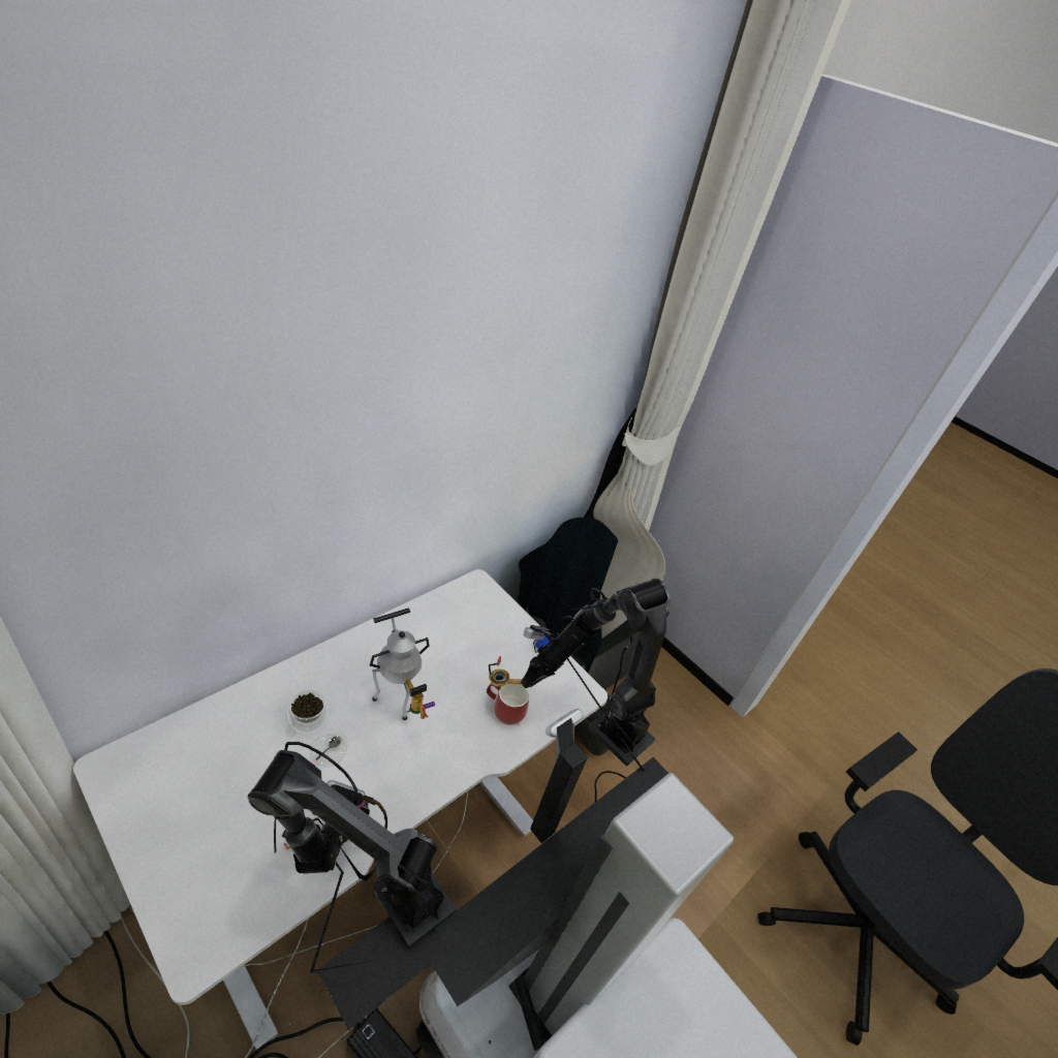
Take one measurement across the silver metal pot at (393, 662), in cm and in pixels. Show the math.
Physical size ≈ 12.6 cm
Edge pixels: (371, 660), (421, 665)
Size in pixels = sqrt((421 - 371)^2 + (665 - 660)^2) = 50 px
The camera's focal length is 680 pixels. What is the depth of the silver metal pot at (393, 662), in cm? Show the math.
Distance from the camera = focal length * physical size / size in pixels = 680 * 12.6 / 50 = 171.4 cm
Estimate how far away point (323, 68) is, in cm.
106.8
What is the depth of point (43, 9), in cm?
82.5
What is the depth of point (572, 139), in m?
1.477
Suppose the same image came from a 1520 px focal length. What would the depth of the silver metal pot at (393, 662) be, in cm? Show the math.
Distance from the camera = focal length * physical size / size in pixels = 1520 * 12.6 / 50 = 383.0 cm
